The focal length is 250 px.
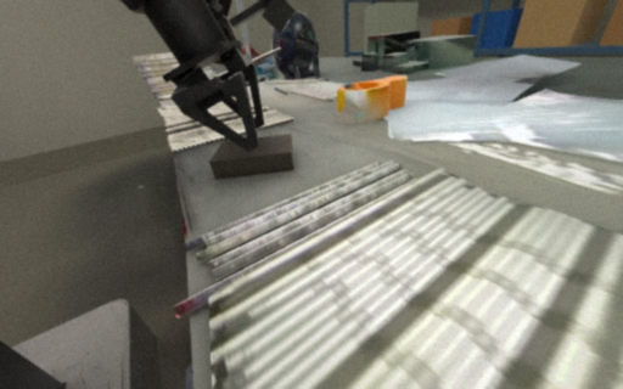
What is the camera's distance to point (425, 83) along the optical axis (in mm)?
653

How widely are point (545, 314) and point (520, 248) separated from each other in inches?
1.80

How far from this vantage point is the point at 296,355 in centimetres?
11.4

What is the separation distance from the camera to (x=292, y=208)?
0.757 ft

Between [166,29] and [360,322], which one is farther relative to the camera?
[166,29]

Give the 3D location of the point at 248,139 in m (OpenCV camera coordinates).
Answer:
(-0.068, -0.060, 0.270)

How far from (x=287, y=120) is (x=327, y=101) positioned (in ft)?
0.581

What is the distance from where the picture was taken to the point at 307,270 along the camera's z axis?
6.12 inches

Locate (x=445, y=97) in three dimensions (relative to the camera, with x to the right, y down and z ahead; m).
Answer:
(0.279, -0.201, 0.515)

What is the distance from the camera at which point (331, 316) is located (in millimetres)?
128

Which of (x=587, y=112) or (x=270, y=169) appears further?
(x=587, y=112)

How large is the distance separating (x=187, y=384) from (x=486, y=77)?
0.967 meters

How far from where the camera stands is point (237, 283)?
15.2cm

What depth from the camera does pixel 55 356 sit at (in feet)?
1.976

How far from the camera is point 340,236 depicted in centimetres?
17.9

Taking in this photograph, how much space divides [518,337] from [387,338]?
55mm

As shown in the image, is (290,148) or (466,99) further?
(466,99)
